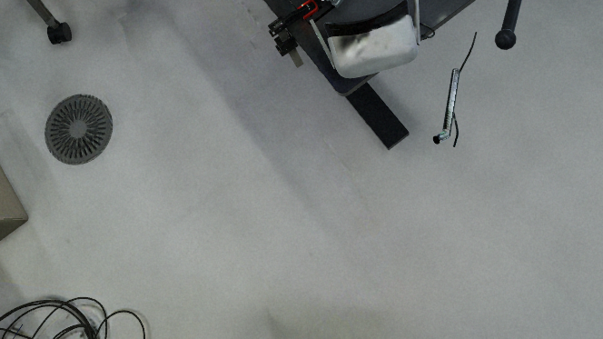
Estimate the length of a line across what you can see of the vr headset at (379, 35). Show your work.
True size ~ 18.1 cm
Edge pixels: (325, 52), (419, 23)
Apparent size = sqrt((419 - 325)**2 + (52 - 23)**2) = 98 px
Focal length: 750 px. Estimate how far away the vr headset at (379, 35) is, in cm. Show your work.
Depth = focal length * true size / apparent size = 750 * 18.1 / 98 = 138.5 cm
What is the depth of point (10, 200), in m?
2.294
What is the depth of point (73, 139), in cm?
235.5
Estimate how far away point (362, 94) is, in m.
2.138
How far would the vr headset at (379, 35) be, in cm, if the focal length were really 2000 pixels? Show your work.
Depth = focal length * true size / apparent size = 2000 * 18.1 / 98 = 369.4 cm
